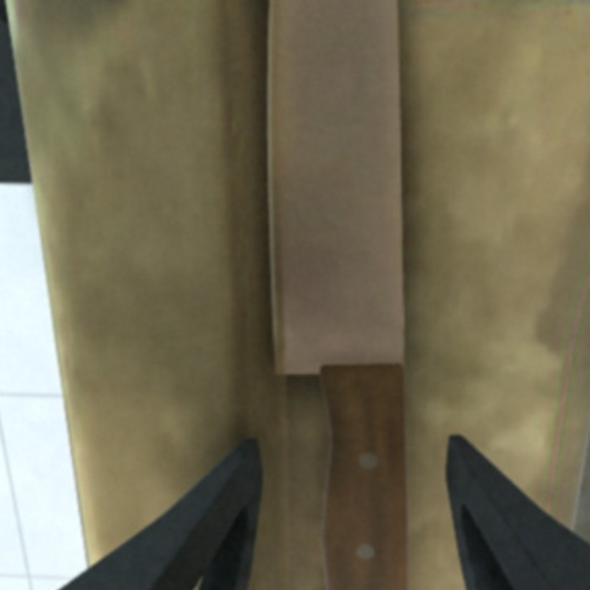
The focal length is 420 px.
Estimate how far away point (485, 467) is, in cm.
8.2
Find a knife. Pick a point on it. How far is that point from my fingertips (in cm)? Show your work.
Where the fingertips would meet: pixel (352, 455), depth ≈ 10.4 cm
Knife: pixel (342, 137), depth ≈ 9.4 cm
Forward = object depth − fingertip depth = 9.4 − 10.4 = -1.0 cm
Right of the fingertips ≈ -0.3 cm
Down from the fingertips ≈ -7.5 cm
Straight-line distance = √(forward² + right² + down²) = √((-1.0)² + (-0.3)² + (-7.5)²) = 7.6 cm
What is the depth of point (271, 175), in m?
0.097
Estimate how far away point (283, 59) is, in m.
0.091
